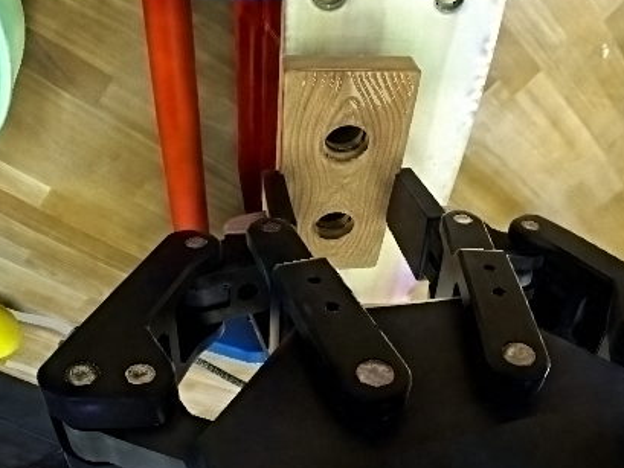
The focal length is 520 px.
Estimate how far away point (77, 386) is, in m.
0.076
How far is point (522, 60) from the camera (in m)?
0.291
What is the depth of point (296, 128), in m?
0.152
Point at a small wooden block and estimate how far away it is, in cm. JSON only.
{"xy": [313, 105], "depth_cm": 14.7}
